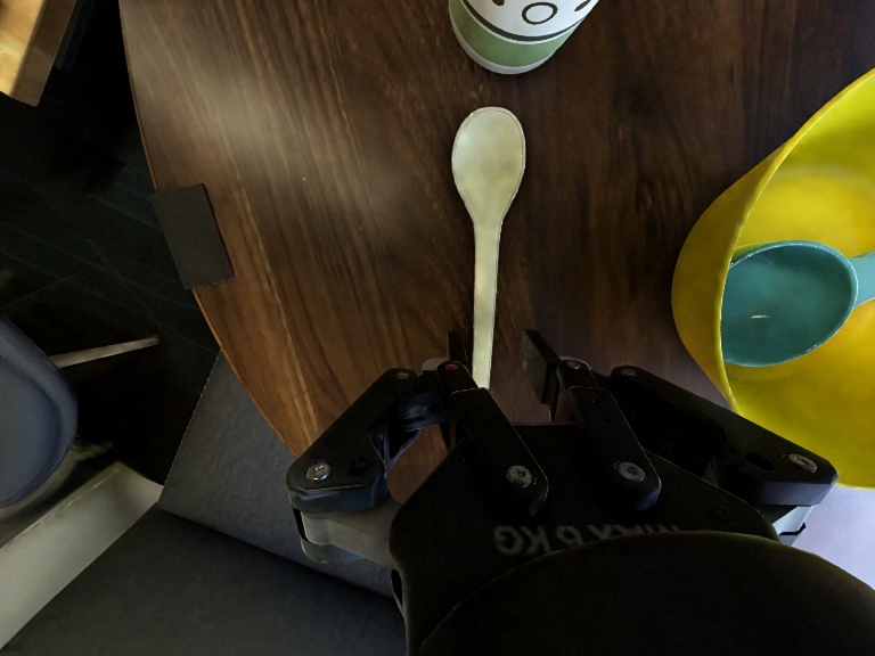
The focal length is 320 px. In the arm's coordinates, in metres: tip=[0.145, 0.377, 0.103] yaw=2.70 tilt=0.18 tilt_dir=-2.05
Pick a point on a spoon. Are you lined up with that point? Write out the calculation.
Spoon: at (492, 155)
Spot straight below the gripper: (485, 341)
Error right in the image ≈ 0.003 m
Error up in the image ≈ 0.097 m
Image right, in the arm's axes = (cos(yaw), sin(yaw)) = (cos(2.70), sin(2.70)) = (-0.904, 0.427)
Image up, in the arm's axes = (-sin(yaw), cos(yaw)) = (-0.427, -0.904)
Move = error right × image right + error up × image up = 0.003 × (-0.904, 0.427) + 0.097 × (-0.427, -0.904) = (-0.044, -0.086) m
Target = tip + move = (0.145, 0.377) + (-0.044, -0.086) = (0.101, 0.291) m
Length of the move = √((-0.044)² + (-0.086)²) = 0.097 m
Lined up (within 0.02 m)? 0.097 ≥ 0.02, so no
